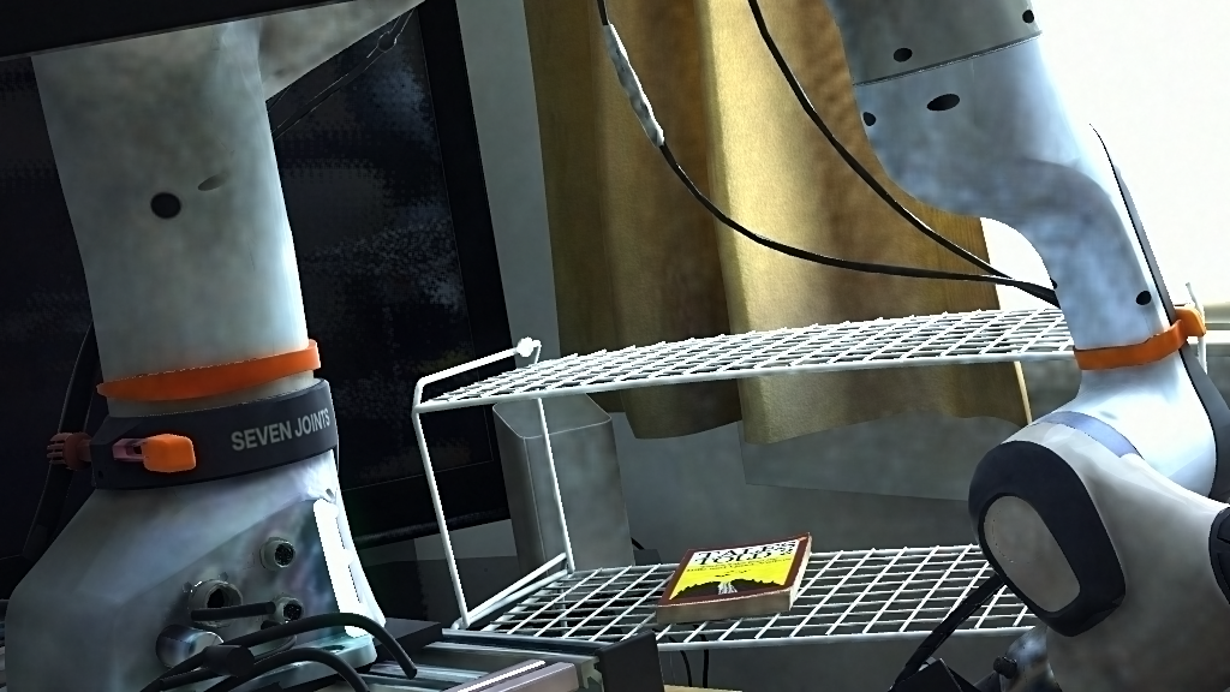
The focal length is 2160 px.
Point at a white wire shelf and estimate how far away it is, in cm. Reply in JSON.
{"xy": [517, 377], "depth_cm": 171.7}
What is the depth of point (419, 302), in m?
2.29
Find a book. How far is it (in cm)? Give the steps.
Location: (738, 592)
Edge pixels: (664, 591), (804, 571)
Size in the image = √((804 - 664)² + (591 - 571)²) = 141 px
Physical size ≈ 11.1 cm
Distance = focal length × physical size / size in the image = 2160 × 11.1 / 141 = 170.0 cm
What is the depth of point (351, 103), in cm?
224.8
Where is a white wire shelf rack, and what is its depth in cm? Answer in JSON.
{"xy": [923, 552], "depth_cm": 176.0}
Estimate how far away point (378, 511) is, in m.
2.30
